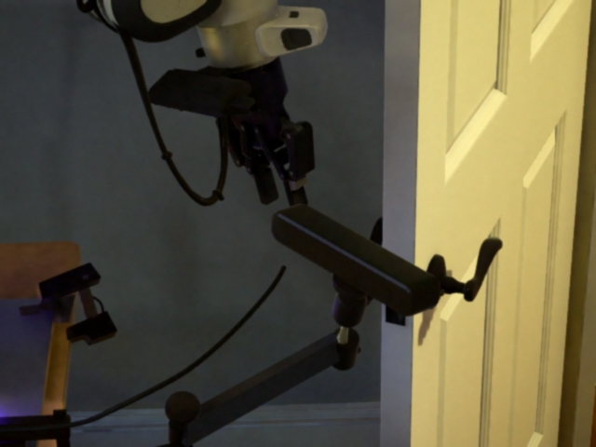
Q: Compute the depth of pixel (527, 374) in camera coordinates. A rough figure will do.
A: 258cm
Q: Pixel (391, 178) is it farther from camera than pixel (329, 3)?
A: No
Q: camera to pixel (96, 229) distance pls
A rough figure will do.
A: 281cm
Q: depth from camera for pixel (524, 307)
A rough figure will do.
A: 247cm
